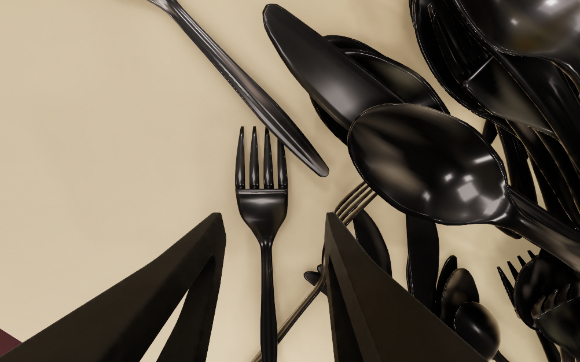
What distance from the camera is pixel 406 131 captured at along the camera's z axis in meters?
0.08

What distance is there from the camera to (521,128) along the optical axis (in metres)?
0.10

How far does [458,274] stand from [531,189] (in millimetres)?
54

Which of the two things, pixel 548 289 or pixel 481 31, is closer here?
pixel 481 31

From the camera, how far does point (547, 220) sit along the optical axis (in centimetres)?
10.2

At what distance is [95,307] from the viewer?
2.14 inches

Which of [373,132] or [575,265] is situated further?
[575,265]

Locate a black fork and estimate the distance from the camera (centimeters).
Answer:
(270,203), 13.0 centimeters

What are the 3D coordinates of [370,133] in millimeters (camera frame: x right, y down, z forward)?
(22, -13, 77)

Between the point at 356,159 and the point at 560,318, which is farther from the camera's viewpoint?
the point at 560,318

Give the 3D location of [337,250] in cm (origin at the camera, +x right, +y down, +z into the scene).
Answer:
(1.3, 1.8, 7.6)

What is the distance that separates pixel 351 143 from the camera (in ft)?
0.25

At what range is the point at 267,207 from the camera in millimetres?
131

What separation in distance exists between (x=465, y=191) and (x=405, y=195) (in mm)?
19

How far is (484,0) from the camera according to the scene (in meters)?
0.07

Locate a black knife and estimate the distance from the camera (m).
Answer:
[297,51], 0.071 m

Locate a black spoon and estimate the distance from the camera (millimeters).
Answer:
(549, 10), 68 millimeters

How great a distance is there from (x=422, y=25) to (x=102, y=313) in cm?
10.9

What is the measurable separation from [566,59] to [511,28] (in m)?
0.01

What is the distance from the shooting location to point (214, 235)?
0.09 metres
